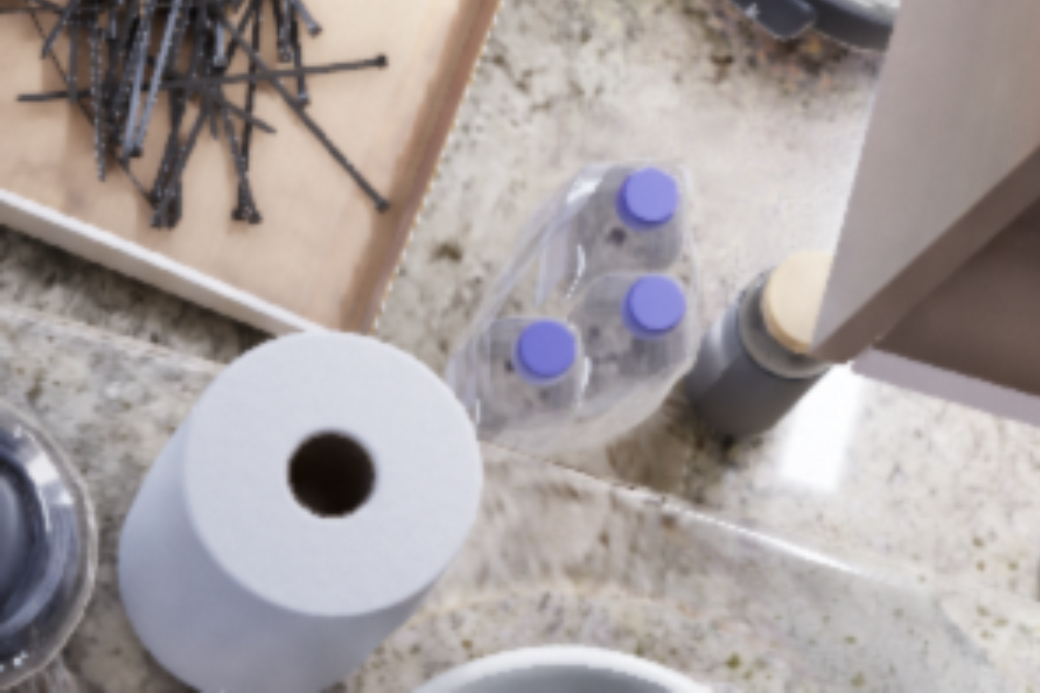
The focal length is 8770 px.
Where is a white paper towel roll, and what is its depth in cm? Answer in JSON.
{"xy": [260, 593], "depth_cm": 421.3}
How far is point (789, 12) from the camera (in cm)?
461.9
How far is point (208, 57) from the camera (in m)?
4.673
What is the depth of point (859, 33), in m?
4.637
